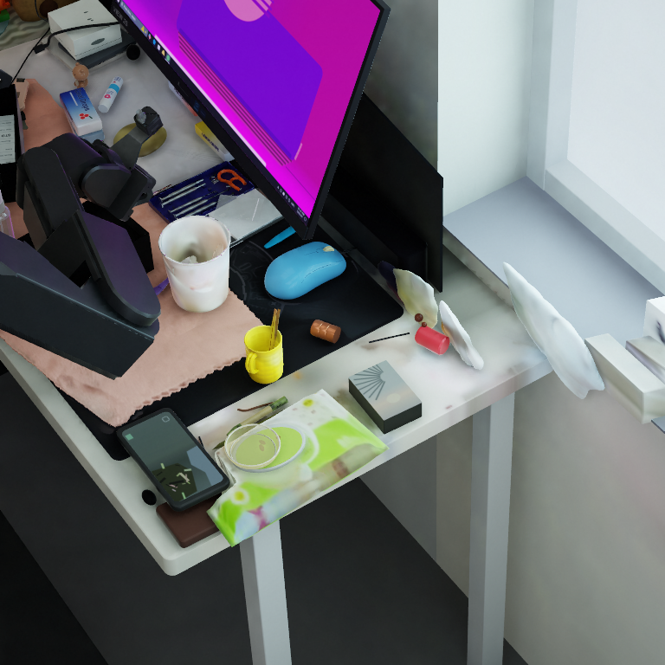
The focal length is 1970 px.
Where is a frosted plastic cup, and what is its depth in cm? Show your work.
Position in the image: (201, 271)
Edges: (194, 215), (194, 312)
Span in pixels = 312 − 215 = 97 px
Actual span ≈ 12.7 cm
Distance = focal length × actual span ÷ span in pixels = 1970 × 12.7 ÷ 97 = 257.9 cm
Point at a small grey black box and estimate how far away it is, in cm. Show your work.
Position in the image: (374, 384)
Edges: (363, 370), (407, 423)
Span in pixels = √((407 − 363)² + (423 − 370)²) = 69 px
Actual span ≈ 9.0 cm
Distance = focal length × actual span ÷ span in pixels = 1970 × 9.0 ÷ 69 = 257.0 cm
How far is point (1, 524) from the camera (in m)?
2.979
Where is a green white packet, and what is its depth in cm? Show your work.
Position in the image: (334, 437)
Edges: (206, 511), (355, 418)
Span in pixels = √((355 − 206)² + (511 − 418)²) = 176 px
Actual span ≈ 22.4 cm
Distance = focal length × actual span ÷ span in pixels = 1970 × 22.4 ÷ 176 = 250.7 cm
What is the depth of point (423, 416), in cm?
245.3
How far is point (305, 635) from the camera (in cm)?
311.4
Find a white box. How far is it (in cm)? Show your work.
Position in the image: (105, 37)
Edges: (64, 47), (121, 35)
Span in pixels = √((121 − 64)² + (47 − 35)²) = 58 px
Actual span ≈ 8.7 cm
Distance = focal length × actual span ÷ span in pixels = 1970 × 8.7 ÷ 58 = 295.5 cm
